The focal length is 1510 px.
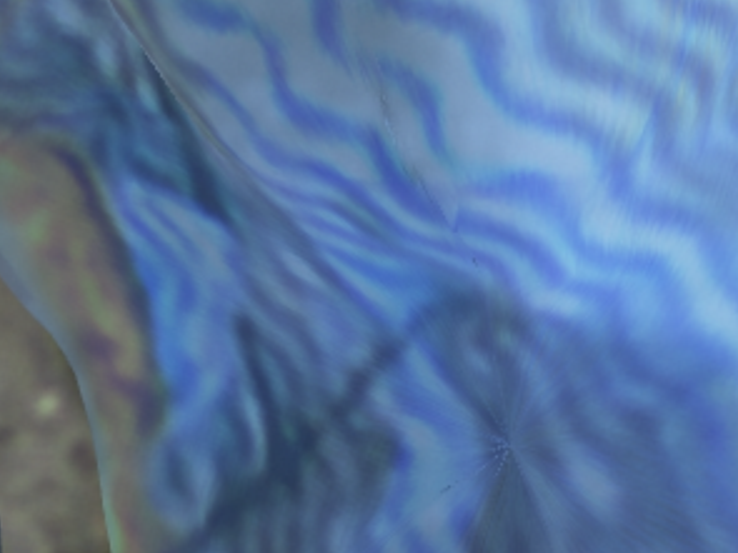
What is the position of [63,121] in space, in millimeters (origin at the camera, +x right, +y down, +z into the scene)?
(-37, -19, 184)

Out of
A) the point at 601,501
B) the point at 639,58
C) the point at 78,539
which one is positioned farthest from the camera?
the point at 78,539

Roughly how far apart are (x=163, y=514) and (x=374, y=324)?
0.05 meters

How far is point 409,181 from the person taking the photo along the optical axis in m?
0.14

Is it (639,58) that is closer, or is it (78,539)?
(639,58)

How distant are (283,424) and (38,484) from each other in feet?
0.11

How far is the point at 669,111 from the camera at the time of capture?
13.2 centimetres

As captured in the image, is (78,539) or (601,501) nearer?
(601,501)

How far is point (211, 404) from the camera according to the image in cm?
18.8

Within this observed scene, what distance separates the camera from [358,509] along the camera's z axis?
0.575 ft

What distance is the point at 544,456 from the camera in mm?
158

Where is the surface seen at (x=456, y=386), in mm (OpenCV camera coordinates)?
(9, 12, 162)

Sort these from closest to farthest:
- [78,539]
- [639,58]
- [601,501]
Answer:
[639,58] → [601,501] → [78,539]

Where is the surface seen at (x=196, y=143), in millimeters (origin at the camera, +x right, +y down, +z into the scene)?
(-19, -15, 167)

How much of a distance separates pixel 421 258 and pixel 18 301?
65 mm

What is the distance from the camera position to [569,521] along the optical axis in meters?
0.16

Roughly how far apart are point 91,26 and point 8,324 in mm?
39

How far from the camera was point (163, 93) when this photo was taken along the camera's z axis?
6.83 inches

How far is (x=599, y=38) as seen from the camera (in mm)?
129

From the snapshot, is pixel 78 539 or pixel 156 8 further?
pixel 78 539

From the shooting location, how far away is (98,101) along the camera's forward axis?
0.602ft

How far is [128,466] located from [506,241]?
0.07m

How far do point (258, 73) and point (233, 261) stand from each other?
4.4cm
